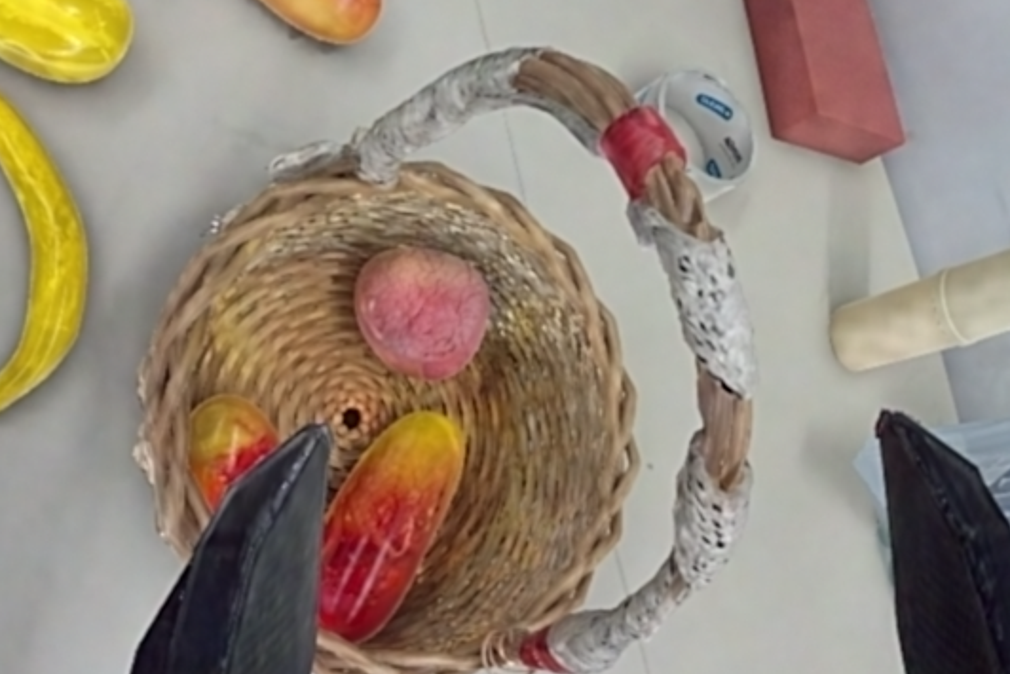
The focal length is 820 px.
Question: How broad is the pink peach at pixel (441, 306)? Give it in mm. Just the number.
Answer: 58

Question: How far would I have to move to get from the red box at pixel (813, 56) to the yellow fruit at pixel (21, 6) in a straight line? Give it in mm. Just the number.
Answer: 534

Question: The red box at pixel (813, 56) or the yellow fruit at pixel (21, 6), which one's closer?
Answer: yellow fruit

